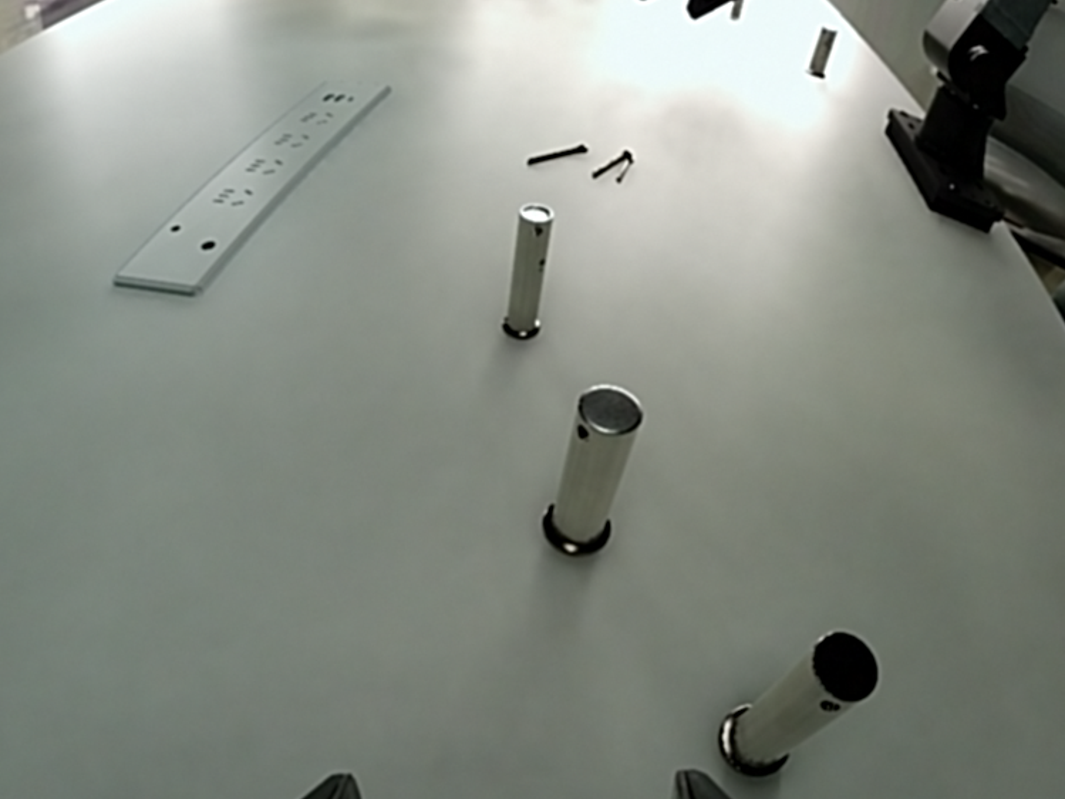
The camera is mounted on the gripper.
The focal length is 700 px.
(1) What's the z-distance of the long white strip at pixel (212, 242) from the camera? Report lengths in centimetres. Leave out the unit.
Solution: 34.1
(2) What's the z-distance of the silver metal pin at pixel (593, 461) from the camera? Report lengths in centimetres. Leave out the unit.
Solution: 21.4
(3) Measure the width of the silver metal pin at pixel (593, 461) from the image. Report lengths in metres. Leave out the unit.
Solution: 0.019
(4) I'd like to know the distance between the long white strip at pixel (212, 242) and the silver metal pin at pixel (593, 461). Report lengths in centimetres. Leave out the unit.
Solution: 26.3
